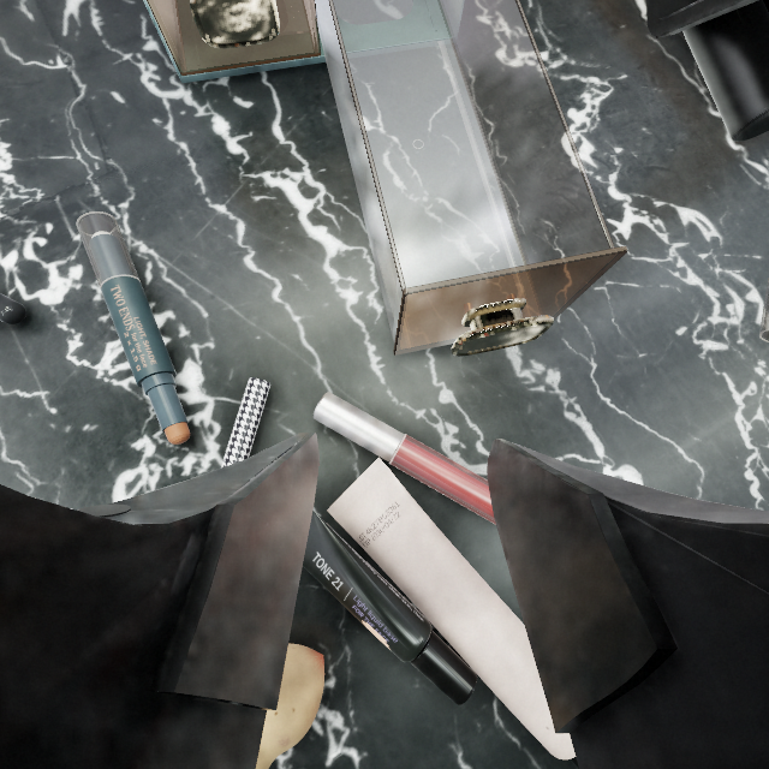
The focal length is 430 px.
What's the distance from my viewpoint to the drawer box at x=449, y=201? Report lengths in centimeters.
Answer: 22.5 centimeters.
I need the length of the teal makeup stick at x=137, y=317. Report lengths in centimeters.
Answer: 8.2 centimeters.
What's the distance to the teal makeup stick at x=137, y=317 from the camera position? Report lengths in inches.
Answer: 7.6 inches.
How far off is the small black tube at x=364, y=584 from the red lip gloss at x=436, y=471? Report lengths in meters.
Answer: 0.053 meters.
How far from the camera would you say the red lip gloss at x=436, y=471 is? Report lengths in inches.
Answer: 7.2 inches.
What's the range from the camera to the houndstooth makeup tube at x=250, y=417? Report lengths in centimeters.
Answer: 19.1 centimeters.
